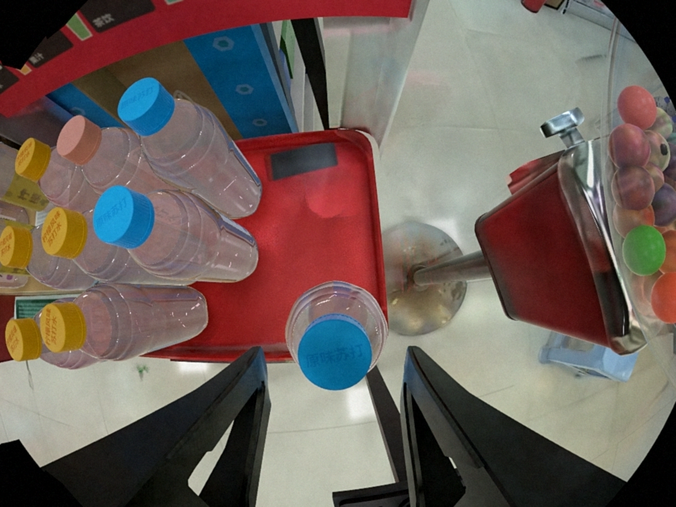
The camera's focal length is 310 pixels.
Q: At what distance from the camera does the blue cap bottle near (181,232) appear?
A: 16.2 centimetres
Q: At what distance from the camera does the spot at (344,155) appear?
A: 33.8 centimetres
Q: At what distance from the camera does the spot at (246,403) appear?
A: 8.8 centimetres
